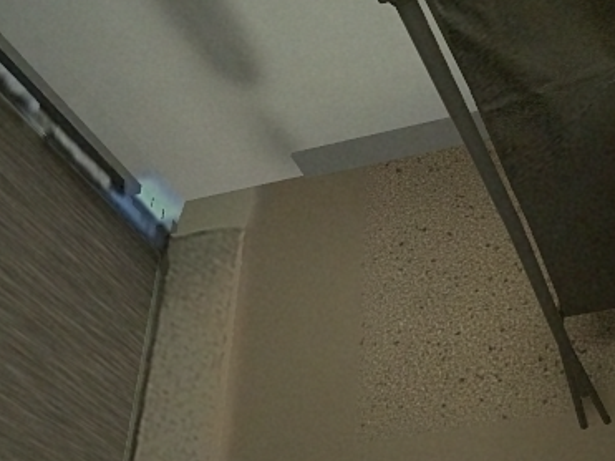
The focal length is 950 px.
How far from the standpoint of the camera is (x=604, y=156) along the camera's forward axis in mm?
1146

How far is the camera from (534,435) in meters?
1.79

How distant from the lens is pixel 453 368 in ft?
6.39

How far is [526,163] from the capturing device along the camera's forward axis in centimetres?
115.4

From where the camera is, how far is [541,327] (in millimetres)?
1916

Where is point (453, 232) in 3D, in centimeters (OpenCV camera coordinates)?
(33.2, 0.5, 214.6)

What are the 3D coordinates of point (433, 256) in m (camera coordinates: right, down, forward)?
(0.285, 0.058, 2.133)

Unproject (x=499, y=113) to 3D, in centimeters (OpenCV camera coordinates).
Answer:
(22.0, -13.4, 107.6)

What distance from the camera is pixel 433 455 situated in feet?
6.10

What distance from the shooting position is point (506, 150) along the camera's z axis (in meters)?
1.13

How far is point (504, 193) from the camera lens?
120.0 centimetres

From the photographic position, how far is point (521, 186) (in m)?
1.20
